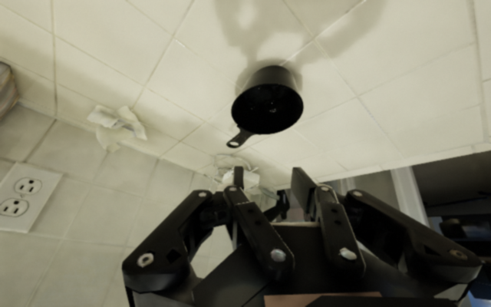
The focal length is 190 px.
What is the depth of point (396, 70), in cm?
22.5
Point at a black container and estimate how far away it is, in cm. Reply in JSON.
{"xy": [255, 101], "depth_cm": 28.3}
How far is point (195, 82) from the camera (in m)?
0.278
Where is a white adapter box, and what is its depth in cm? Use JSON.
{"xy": [225, 177], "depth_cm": 52.2}
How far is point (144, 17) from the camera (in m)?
0.207
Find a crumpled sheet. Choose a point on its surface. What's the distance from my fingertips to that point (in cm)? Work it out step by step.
Where the fingertips would meet: at (266, 175), depth ≈ 17.0 cm
Crumpled sheet: at (126, 122), depth ≈ 38.3 cm
Forward = object depth - fingertip depth = 38.3 - 17.0 = 21.3 cm
Right of the fingertips ≈ -25.6 cm
Down from the fingertips ≈ -8.1 cm
Distance = sqrt(forward^2 + right^2 + down^2) = sqrt(21.3^2 + (-25.6)^2 + (-8.1)^2) = 34.3 cm
